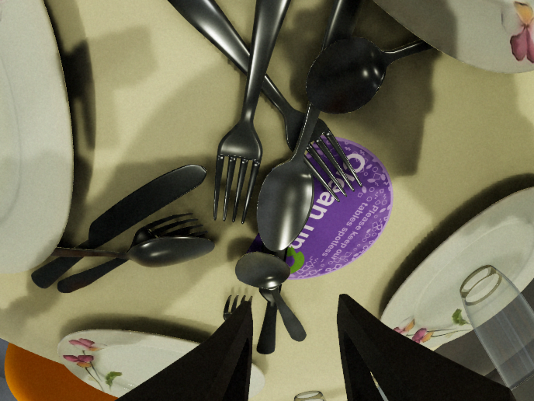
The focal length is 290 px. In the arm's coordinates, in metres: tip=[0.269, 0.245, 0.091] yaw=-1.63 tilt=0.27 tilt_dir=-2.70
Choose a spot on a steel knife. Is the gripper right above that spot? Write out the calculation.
Steel knife: at (173, 190)
Going straight down, the gripper lands at: (271, 195)
Offset right in the image ≈ -0.060 m
Offset up in the image ≈ 0.006 m
Image right, in the arm's axes = (cos(yaw), sin(yaw)) = (cos(-1.63), sin(-1.63)) = (-0.059, -0.998)
Image up, in the arm's axes = (-sin(yaw), cos(yaw)) = (0.998, -0.059)
Move = offset right · image right + offset up · image up = -0.060 · (-0.059, -0.998) + 0.006 · (0.998, -0.059) = (0.010, 0.060) m
Goal = tip + move = (0.269, 0.245) + (0.010, 0.060) = (0.279, 0.305) m
Distance to move = √(0.010² + 0.060²) = 0.061 m
Lined up (within 0.02 m)? 0.061 ≥ 0.02, so no
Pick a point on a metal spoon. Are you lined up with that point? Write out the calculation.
Metal spoon: at (253, 272)
Going straight down, the gripper lands at: (271, 195)
Offset right in the image ≈ -0.017 m
Offset up in the image ≈ -0.069 m
Image right, in the arm's axes = (cos(yaw), sin(yaw)) = (cos(-1.63), sin(-1.63)) = (-0.059, -0.998)
Image up, in the arm's axes = (-sin(yaw), cos(yaw)) = (0.998, -0.059)
Move = offset right · image right + offset up · image up = -0.017 · (-0.059, -0.998) + (-0.069) · (0.998, -0.059) = (-0.068, 0.021) m
Goal = tip + move = (0.269, 0.245) + (-0.068, 0.021) = (0.201, 0.266) m
Distance to move = √((-0.068)² + 0.021²) = 0.071 m
Lined up (within 0.02 m)? 0.071 ≥ 0.02, so no
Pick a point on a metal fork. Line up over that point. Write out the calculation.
Metal fork: at (244, 130)
Going straight down, the gripper lands at: (271, 195)
Offset right in the image ≈ -0.014 m
Offset up in the image ≈ 0.042 m
Image right, in the arm's axes = (cos(yaw), sin(yaw)) = (cos(-1.63), sin(-1.63)) = (-0.059, -0.998)
Image up, in the arm's axes = (-sin(yaw), cos(yaw)) = (0.998, -0.059)
Move = offset right · image right + offset up · image up = -0.014 · (-0.059, -0.998) + 0.042 · (0.998, -0.059) = (0.043, 0.011) m
Goal = tip + move = (0.269, 0.245) + (0.043, 0.011) = (0.312, 0.256) m
Distance to move = √(0.043² + 0.011²) = 0.044 m
Lined up before the move (within 0.02 m)? 0.044 ≥ 0.02, so no
